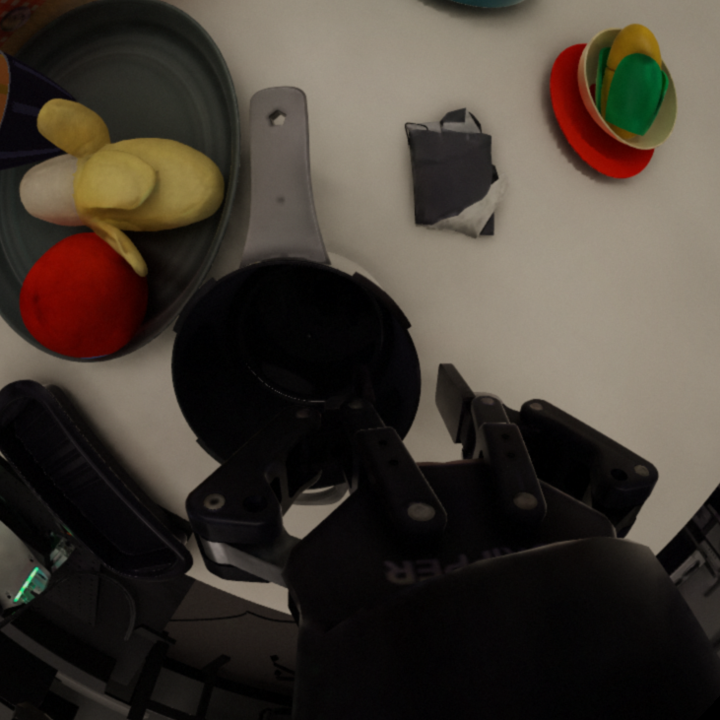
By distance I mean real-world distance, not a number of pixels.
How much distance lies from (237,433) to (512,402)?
191 millimetres

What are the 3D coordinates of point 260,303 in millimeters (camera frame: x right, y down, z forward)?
(-62, -35, 221)

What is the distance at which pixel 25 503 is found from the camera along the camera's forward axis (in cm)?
35.7

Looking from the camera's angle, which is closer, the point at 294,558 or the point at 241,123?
the point at 294,558

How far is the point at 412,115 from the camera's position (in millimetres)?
180

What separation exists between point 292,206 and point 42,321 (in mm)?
142

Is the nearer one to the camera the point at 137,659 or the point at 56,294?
the point at 56,294

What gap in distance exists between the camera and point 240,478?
0.286 feet

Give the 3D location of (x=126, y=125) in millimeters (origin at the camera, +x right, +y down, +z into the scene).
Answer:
(-148, -151, 167)

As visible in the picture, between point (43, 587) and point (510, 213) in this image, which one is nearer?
point (510, 213)

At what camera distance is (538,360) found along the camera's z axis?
0.794 ft

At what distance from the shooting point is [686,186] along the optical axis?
0.190 m

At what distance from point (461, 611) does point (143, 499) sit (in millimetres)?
335

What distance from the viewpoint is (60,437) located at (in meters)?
0.263

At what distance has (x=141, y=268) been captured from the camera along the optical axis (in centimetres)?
14.7

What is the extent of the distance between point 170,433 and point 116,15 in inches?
12.38

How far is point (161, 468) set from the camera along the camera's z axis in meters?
0.276

